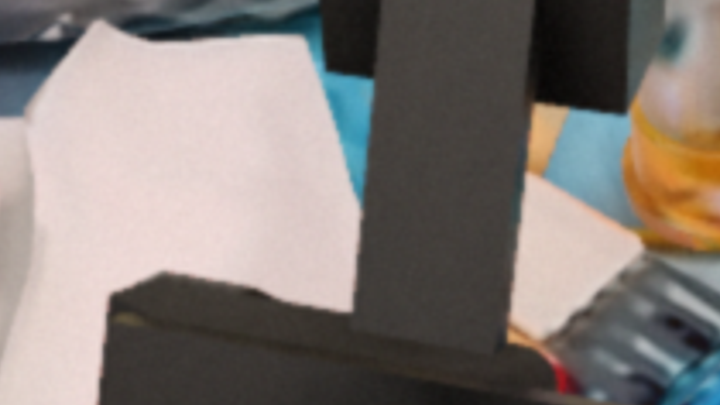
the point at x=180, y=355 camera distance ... 29.8 centimetres
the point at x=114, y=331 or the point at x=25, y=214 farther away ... The point at x=25, y=214
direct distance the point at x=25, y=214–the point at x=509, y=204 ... 32.9 centimetres
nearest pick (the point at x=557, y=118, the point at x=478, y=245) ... The point at x=478, y=245
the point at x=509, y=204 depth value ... 26.3 centimetres
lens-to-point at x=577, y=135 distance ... 58.4 centimetres
